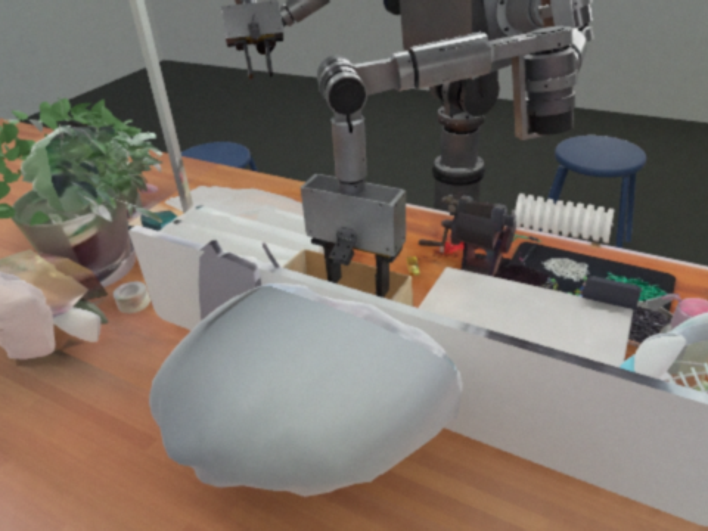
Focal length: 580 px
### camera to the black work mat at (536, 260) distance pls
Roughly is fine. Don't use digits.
Forty-eight inches

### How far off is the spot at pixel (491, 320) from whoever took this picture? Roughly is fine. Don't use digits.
Thirty-five inches

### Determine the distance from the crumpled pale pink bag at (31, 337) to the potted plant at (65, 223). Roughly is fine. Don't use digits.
Nine inches

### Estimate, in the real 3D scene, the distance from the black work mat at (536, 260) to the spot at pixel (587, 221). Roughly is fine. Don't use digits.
Nine inches

